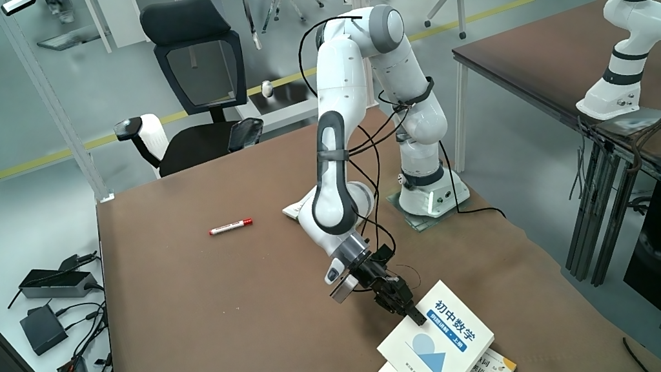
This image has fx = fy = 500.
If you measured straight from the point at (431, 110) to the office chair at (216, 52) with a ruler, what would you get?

approximately 164 centimetres

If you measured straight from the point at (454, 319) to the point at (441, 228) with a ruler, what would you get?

approximately 42 centimetres

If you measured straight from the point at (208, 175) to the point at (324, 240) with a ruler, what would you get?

approximately 90 centimetres

